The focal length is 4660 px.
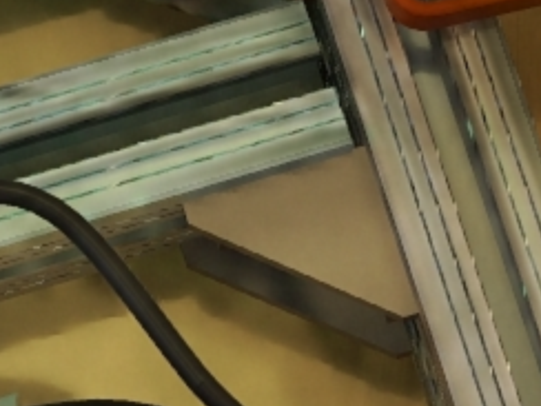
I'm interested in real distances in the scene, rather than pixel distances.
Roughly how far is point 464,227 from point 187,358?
92 mm

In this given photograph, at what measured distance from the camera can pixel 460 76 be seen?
1.06m

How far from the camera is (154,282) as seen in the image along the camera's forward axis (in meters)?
1.09

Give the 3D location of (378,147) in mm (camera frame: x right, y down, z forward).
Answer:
(24, -13, 1058)

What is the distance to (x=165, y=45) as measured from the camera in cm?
106.5

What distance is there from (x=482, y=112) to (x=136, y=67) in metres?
0.08

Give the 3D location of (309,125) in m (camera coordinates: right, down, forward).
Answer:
(0.009, -0.018, 1.059)

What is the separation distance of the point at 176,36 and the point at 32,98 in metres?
0.04

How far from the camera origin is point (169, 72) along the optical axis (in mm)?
1063

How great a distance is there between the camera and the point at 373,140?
3.474 ft

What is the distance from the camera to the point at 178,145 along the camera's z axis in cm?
105.7

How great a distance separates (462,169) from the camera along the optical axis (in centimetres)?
107.0

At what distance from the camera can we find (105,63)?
3.488 feet

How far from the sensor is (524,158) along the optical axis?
1058 millimetres

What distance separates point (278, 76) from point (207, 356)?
0.07 metres

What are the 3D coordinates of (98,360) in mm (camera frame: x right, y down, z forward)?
(-40, 37, 1080)
